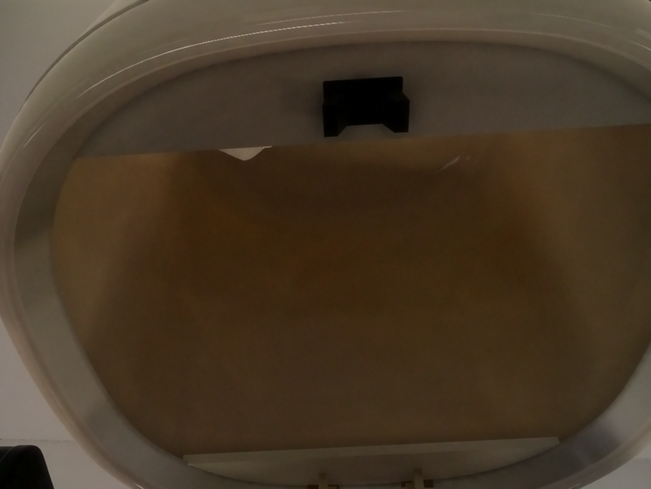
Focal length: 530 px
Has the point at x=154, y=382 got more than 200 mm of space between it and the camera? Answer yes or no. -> no
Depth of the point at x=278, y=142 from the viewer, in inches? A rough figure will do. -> 3 in
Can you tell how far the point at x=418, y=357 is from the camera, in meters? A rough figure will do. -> 0.18 m
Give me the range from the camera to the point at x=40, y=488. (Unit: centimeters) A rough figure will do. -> 7 cm
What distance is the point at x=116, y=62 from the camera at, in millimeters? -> 61 mm
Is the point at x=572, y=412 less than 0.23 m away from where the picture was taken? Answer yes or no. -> yes
